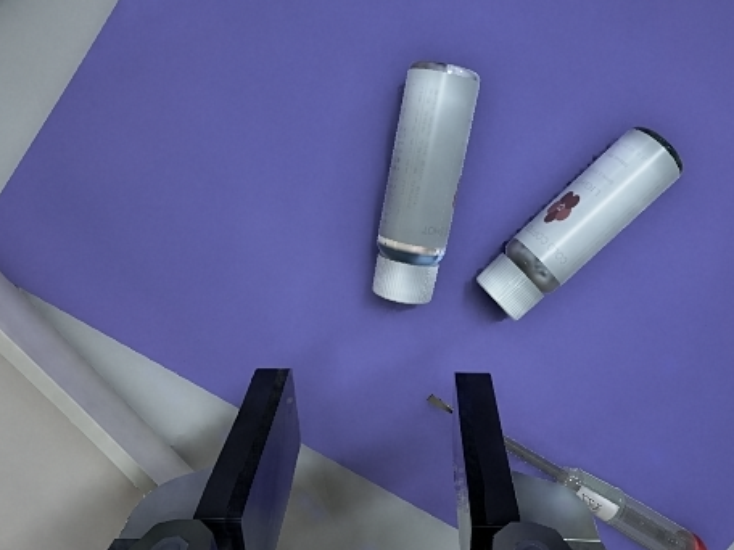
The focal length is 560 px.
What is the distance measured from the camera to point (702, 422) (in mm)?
225

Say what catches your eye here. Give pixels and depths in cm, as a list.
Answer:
- screwdriver (652, 523): 22.0 cm
- small bottle (443, 153): 17.5 cm

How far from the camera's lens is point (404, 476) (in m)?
0.23

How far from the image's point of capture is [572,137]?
19.8 centimetres

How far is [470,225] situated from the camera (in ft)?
0.67

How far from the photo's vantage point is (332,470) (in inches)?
8.97

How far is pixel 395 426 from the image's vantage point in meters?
0.22

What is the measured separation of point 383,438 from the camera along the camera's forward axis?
0.733 ft

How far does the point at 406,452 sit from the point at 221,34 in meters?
0.17

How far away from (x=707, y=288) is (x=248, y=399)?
0.19 m

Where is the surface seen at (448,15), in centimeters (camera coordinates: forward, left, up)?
(18.8, -2.8, 8.9)

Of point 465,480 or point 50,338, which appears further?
point 50,338

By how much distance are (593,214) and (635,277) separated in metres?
0.05

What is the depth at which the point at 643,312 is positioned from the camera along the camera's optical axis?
21.4cm

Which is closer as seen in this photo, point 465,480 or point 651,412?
point 465,480

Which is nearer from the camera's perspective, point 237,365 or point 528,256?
point 528,256

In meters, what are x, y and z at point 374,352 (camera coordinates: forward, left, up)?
(0.215, -0.003, -0.030)

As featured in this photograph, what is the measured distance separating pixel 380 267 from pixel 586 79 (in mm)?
100
